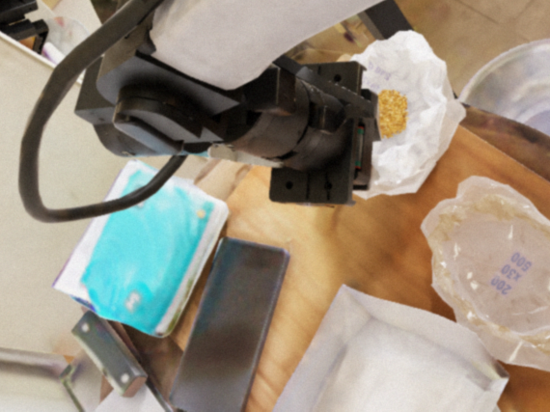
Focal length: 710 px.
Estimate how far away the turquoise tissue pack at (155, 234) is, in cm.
62.2
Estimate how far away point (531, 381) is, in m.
0.524
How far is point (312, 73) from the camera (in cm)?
39.3
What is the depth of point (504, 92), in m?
1.344
